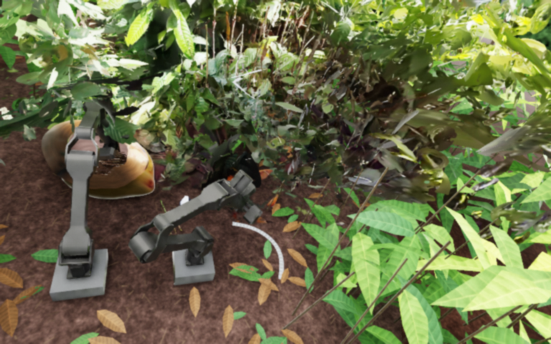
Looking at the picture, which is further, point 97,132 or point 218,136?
point 218,136

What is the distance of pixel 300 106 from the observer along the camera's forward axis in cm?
136.4

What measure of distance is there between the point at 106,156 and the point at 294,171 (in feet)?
2.460

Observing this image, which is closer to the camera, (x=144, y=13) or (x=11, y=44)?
(x=144, y=13)

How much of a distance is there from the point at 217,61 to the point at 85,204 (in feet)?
2.617

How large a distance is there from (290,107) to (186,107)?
0.459 m

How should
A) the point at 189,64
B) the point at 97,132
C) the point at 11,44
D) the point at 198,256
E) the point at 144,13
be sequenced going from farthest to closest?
the point at 11,44
the point at 189,64
the point at 144,13
the point at 97,132
the point at 198,256

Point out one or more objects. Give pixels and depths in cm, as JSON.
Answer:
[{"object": "leaf", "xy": [177, 24], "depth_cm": 125.7}]

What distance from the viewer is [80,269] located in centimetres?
91.1

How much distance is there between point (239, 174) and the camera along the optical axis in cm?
94.9

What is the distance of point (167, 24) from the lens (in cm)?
126.8

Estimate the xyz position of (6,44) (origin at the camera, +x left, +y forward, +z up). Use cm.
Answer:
(167.9, 183.7, 79.8)

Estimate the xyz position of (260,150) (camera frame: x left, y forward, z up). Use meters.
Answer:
(0.070, 1.400, 0.101)

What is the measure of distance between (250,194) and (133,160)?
1.847 ft

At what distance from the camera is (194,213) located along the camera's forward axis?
855 mm

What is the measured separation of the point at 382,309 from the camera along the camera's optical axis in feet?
2.439

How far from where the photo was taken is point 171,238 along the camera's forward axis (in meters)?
0.901

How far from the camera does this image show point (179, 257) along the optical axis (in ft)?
3.578
